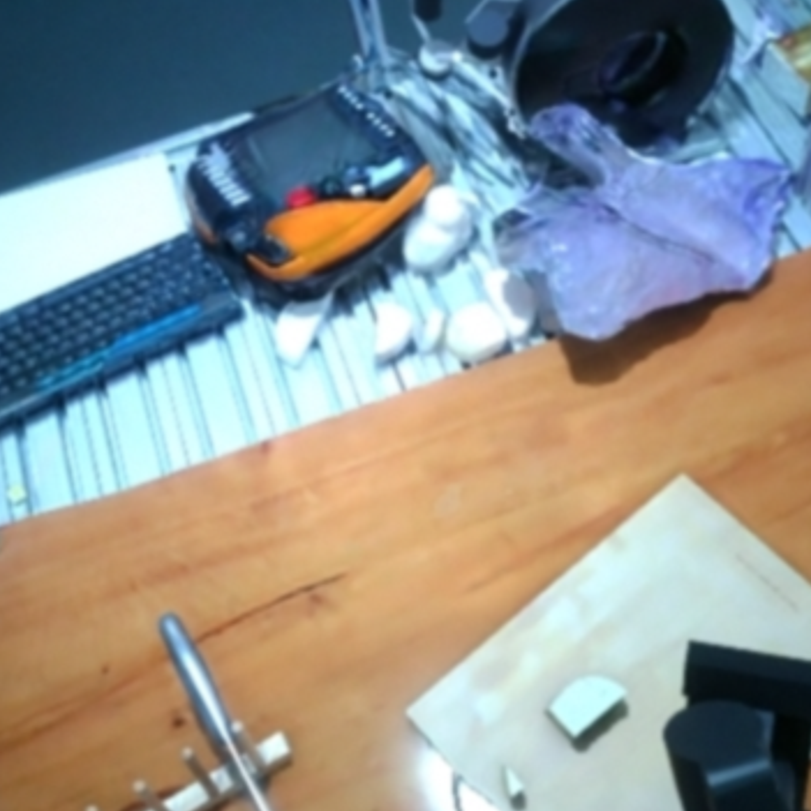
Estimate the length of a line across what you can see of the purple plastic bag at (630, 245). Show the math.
True span ≈ 17.1 cm
Edges: (606, 336), (655, 157)
Span in pixels = √((655 - 606)² + (336 - 157)²) = 186 px
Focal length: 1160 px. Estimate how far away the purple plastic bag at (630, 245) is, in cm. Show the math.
Depth = focal length · true span / span in pixels = 1160 · 17.1 / 186 = 106.6 cm
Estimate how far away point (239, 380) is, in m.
1.213
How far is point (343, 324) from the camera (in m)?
1.216
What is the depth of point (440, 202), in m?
1.176
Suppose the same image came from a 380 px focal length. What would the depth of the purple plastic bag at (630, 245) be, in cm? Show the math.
Depth = focal length · true span / span in pixels = 380 · 17.1 / 186 = 34.9 cm
